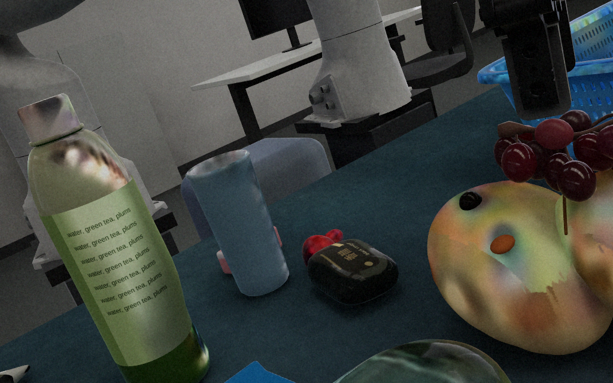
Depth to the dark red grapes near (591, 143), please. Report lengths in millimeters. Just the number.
271

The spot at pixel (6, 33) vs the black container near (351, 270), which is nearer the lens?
black container near (351, 270)

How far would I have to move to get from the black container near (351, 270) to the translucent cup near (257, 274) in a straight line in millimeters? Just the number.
96

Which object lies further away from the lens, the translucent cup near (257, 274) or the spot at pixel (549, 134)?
translucent cup near (257, 274)

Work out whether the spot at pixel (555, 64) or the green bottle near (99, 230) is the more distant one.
green bottle near (99, 230)

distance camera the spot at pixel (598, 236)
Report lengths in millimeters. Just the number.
255

